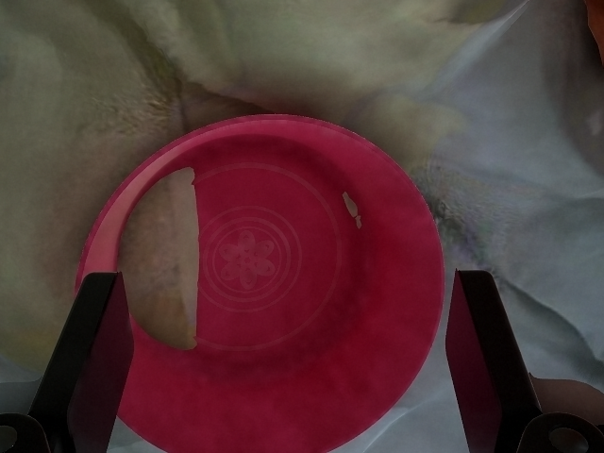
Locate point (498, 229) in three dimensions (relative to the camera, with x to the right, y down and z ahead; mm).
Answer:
(77, 1, 281)

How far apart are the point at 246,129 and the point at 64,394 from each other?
0.142 meters

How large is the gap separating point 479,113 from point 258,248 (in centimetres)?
9.4

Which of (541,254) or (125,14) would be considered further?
(541,254)

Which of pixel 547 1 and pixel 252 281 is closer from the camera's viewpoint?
pixel 547 1

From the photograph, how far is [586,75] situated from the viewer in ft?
0.729

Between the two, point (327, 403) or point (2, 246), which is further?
point (327, 403)

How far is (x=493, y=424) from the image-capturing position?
0.362ft

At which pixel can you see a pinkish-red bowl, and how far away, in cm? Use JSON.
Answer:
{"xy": [348, 328], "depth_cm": 28.1}

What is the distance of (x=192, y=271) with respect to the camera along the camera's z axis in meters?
0.266

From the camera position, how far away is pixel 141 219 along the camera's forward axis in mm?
254

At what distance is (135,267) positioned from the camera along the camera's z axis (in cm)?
25.7

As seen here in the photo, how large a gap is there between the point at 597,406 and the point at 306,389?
6.70 inches

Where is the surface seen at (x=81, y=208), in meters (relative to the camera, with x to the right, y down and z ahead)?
(-0.074, -0.006, 0.243)

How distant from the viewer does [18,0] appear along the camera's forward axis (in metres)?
0.211

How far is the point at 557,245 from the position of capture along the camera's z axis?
28.2 centimetres

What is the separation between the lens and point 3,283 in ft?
0.793

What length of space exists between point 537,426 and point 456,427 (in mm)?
238
